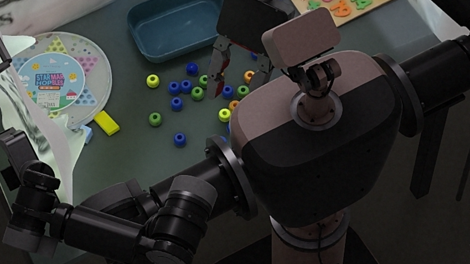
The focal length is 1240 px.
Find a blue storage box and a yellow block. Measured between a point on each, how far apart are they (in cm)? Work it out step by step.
Blue storage box: at (186, 24), depth ≈ 293.7 cm
Yellow block: at (110, 123), depth ≈ 280.0 cm
Offset across the image ≈ 28.9 cm
Depth offset = 293.7 - 280.0 = 13.7 cm
Total distance = sqrt(offset across the image^2 + depth offset^2) = sqrt(28.9^2 + 13.7^2) = 32.0 cm
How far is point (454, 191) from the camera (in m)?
3.494
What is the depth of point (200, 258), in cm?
343.8
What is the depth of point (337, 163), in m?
2.161
